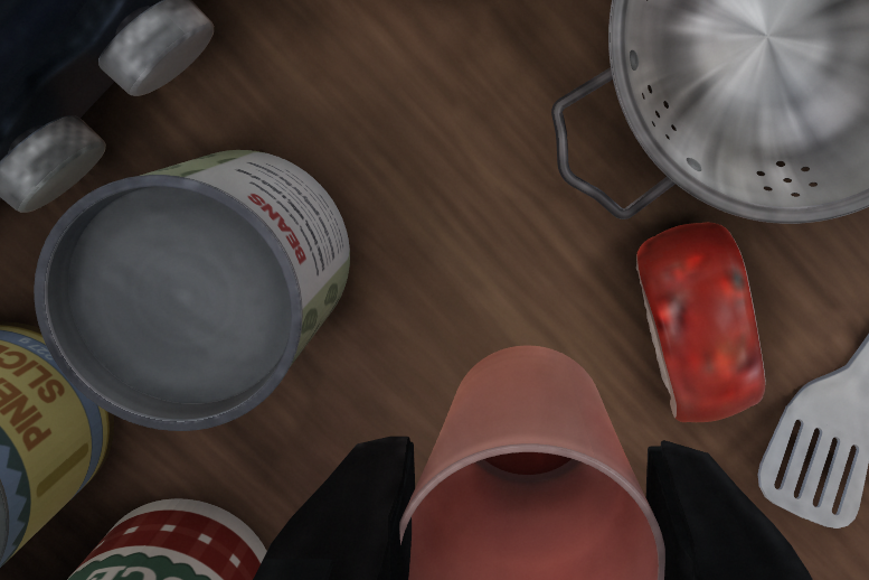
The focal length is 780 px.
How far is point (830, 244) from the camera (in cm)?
24.3
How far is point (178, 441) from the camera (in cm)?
25.8
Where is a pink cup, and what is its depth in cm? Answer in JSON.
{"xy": [513, 441], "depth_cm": 11.6}
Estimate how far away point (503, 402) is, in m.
0.13
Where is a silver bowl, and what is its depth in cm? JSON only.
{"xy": [761, 16], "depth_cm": 22.2}
